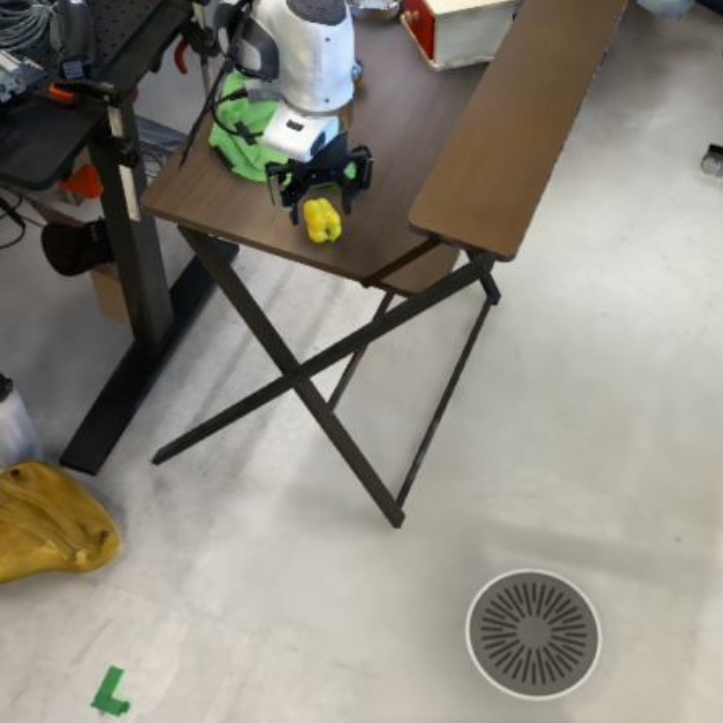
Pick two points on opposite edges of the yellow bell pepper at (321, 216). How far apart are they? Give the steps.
Physical span ~ 5.8 cm
Edges: (319, 199), (325, 239)
Span in pixels = sqrt((325 - 319)**2 + (239 - 199)**2) = 40 px
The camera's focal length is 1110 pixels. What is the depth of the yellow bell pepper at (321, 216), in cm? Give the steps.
Depth = focal length * physical span / span in pixels = 1110 * 5.8 / 40 = 160.9 cm
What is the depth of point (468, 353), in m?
2.292
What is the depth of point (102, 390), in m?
2.144
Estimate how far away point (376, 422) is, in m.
2.206
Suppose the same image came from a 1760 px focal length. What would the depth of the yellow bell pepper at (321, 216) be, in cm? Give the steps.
Depth = focal length * physical span / span in pixels = 1760 * 5.8 / 40 = 255.2 cm
